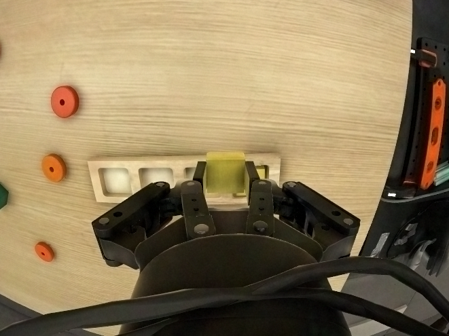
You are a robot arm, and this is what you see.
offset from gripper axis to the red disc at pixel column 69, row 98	0.172m to the left / 0.058m up
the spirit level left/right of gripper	right
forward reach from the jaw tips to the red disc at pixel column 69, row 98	0.058m
